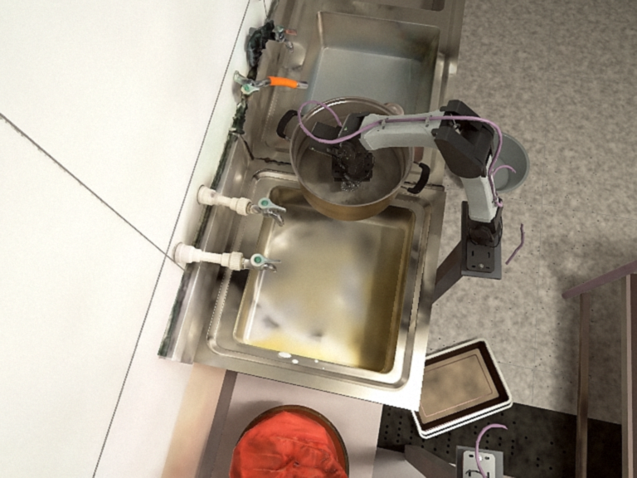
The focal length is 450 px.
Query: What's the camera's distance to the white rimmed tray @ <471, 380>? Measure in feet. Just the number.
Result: 6.4
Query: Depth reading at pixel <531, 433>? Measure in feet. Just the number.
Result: 6.2
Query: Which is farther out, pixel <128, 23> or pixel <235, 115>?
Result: pixel <235, 115>
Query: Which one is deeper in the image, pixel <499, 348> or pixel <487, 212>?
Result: pixel <499, 348>
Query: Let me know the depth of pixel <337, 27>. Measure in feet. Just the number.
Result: 5.0
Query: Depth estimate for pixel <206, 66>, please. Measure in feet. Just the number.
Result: 3.2
